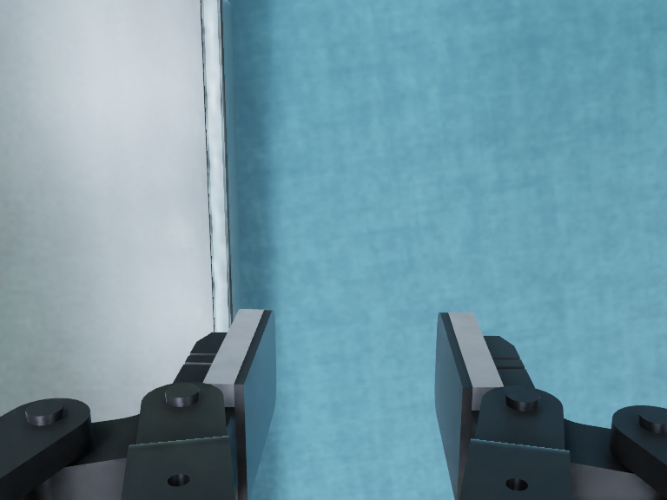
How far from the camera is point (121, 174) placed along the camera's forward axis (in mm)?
253

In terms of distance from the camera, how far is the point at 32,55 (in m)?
0.244

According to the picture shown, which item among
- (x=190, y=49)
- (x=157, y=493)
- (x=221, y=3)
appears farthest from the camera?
(x=190, y=49)

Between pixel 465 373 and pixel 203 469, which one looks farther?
pixel 465 373

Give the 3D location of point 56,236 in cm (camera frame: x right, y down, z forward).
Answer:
(-8.8, -0.4, 26.0)

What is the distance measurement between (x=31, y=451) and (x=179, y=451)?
2.3 centimetres

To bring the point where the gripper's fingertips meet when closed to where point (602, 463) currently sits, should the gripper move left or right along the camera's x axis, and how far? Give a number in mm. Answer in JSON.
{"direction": "right", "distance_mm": 34}

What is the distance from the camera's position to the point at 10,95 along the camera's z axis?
24.7 centimetres

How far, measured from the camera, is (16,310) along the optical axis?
26.7 centimetres

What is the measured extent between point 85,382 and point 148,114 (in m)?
0.094

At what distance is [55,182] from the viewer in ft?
0.836

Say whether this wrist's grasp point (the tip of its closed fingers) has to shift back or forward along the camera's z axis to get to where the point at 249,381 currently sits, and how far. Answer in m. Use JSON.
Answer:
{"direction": "back", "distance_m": 0.026}

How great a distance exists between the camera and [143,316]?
0.875 ft

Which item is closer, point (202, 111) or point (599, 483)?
point (599, 483)

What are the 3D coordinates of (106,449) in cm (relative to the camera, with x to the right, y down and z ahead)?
(-3.3, 2.9, 11.6)

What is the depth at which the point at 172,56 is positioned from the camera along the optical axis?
9.54 inches

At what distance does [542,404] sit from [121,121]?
0.570 ft

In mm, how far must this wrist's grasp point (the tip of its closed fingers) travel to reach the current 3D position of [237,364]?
32

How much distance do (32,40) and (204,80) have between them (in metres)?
0.067

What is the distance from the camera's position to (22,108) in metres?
0.248

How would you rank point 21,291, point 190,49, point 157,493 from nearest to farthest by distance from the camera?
point 157,493, point 190,49, point 21,291

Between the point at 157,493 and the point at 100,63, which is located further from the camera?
the point at 100,63

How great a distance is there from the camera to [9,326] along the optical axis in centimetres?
26.9

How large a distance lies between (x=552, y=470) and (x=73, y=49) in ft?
0.662

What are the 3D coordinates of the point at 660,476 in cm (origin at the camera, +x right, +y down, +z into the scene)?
(4.3, 3.0, 10.3)

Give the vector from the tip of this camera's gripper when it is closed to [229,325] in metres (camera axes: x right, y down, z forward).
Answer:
(-0.034, -0.002, 0.070)
